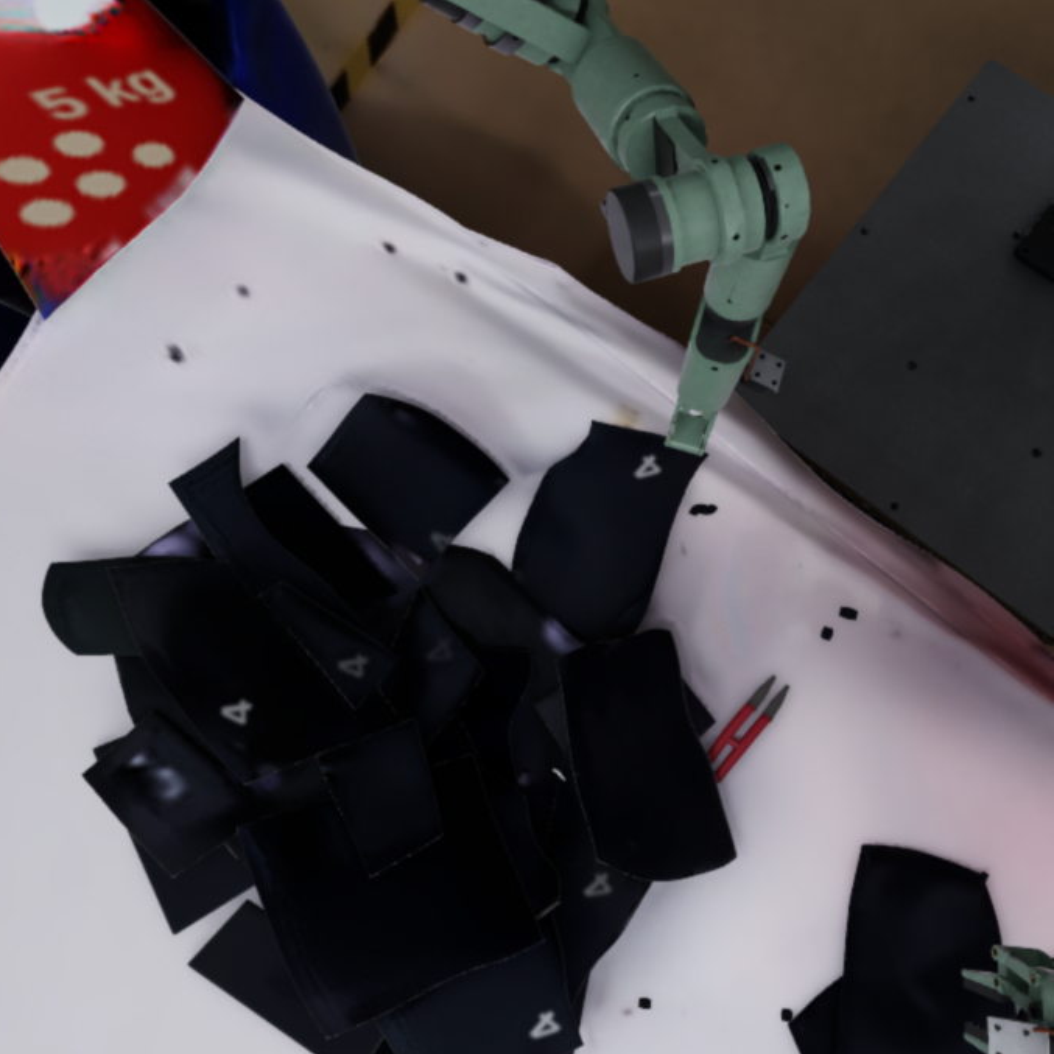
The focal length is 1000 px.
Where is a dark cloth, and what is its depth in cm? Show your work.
Position in the image: (639, 489)
Endpoints: (561, 625), (638, 430)
Span in the image = √((638 − 561)² + (625 − 430)²) = 210 px
Physical span ≈ 21.0 cm
Distance = focal length × physical span / span in the image = 1000 × 21.0 / 210 = 100.0 cm
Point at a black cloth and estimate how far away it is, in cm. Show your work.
Position in the image: (664, 774)
Endpoints: (606, 641), (673, 880)
Span in the image = √((673 − 606)² + (880 − 641)²) = 248 px
Physical span ≈ 22.1 cm
Distance = focal length × physical span / span in the image = 1000 × 22.1 / 248 = 89.1 cm
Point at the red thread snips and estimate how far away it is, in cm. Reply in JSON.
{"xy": [757, 729], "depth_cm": 95.0}
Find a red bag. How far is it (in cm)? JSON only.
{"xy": [8, 89], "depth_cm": 100.1}
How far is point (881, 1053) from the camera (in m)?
0.89
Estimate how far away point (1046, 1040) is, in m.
0.63
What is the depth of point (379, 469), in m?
1.01
